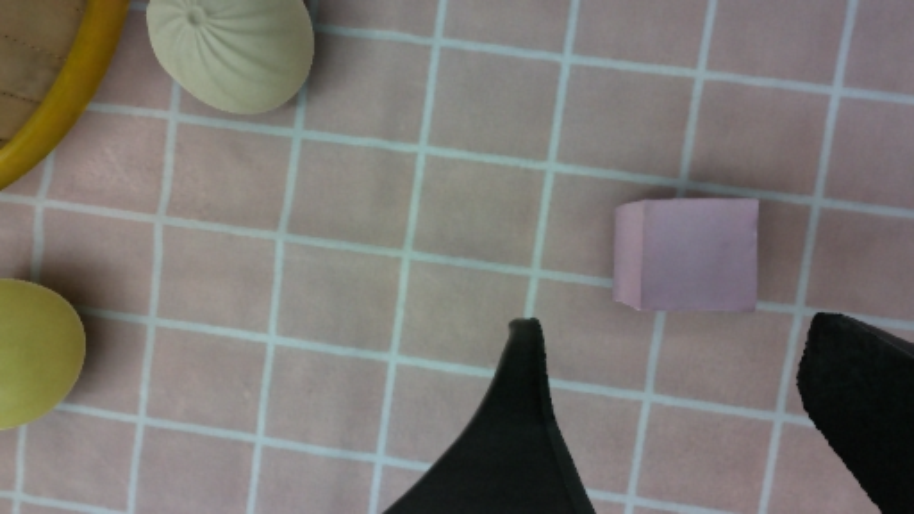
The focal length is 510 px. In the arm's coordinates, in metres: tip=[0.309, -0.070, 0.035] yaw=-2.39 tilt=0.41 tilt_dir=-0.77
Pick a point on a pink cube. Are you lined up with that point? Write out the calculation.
Pink cube: pixel (714, 272)
Spot straight below the gripper: (600, 303)
Offset right in the picture ≈ 0.026 m
Offset up in the picture ≈ 0.014 m
Picture right, in the arm's axes = (cos(yaw), sin(yaw)) = (cos(-2.39), sin(-2.39)) = (-0.731, -0.683)
Picture up, in the arm's axes = (-sin(yaw), cos(yaw)) = (0.683, -0.731)
Move = offset right × picture right + offset up × picture up = 0.026 × (-0.731, -0.683) + 0.014 × (0.683, -0.731) = (-0.009, -0.028) m
Target = tip + move = (0.309, -0.070) + (-0.009, -0.028) = (0.300, -0.098) m
Distance to move = √((-0.009)² + (-0.028)²) = 0.029 m
Lined up (within 0.02 m)? 0.029 ≥ 0.02, so no
